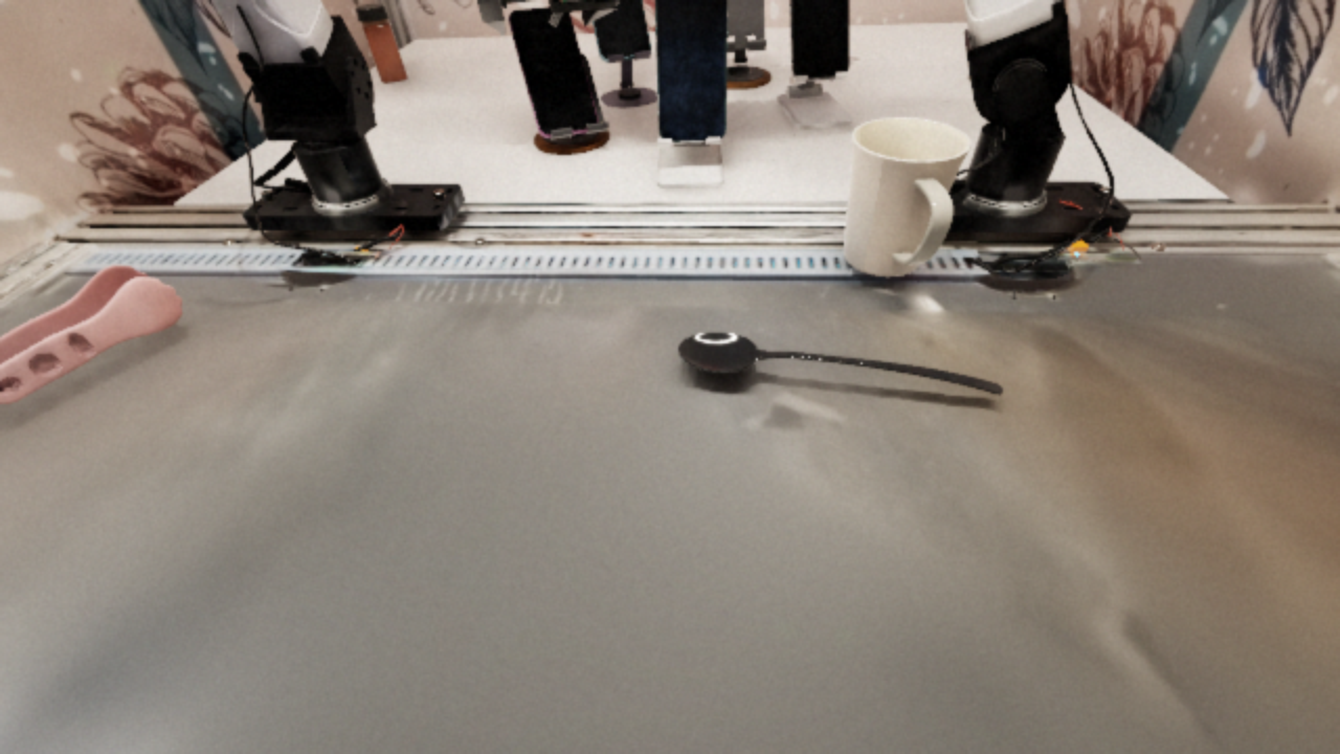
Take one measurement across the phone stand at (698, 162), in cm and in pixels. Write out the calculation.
Physical span ≈ 7.3 cm
Endpoints: (657, 162), (722, 162)
Span in pixels = 722 - 657 = 65 px
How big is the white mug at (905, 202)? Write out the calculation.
Physical span ≈ 12.1 cm
Endpoints: (900, 276), (913, 117)
Span in pixels = √((913 - 900)² + (276 - 117)²) = 160 px
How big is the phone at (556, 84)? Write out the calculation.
Physical span ≈ 14.0 cm
Endpoints: (536, 8), (568, 127)
Span in pixels = √((568 - 536)² + (127 - 8)²) = 123 px
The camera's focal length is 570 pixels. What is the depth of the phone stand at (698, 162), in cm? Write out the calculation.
Distance = focal length × physical span / span in pixels = 570 × 7.3 / 65 = 64.0 cm
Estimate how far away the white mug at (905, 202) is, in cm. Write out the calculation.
Distance = focal length × physical span / span in pixels = 570 × 12.1 / 160 = 43.1 cm
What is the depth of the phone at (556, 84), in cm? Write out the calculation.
Distance = focal length × physical span / span in pixels = 570 × 14.0 / 123 = 64.9 cm
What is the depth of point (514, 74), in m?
0.940
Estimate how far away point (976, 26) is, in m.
0.417
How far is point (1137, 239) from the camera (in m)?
0.508
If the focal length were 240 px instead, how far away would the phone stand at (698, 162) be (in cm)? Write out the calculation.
Distance = focal length × physical span / span in pixels = 240 × 7.3 / 65 = 27.0 cm
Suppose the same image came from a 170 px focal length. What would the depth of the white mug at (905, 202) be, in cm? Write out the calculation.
Distance = focal length × physical span / span in pixels = 170 × 12.1 / 160 = 12.9 cm
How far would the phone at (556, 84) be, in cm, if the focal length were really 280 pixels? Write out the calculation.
Distance = focal length × physical span / span in pixels = 280 × 14.0 / 123 = 31.9 cm
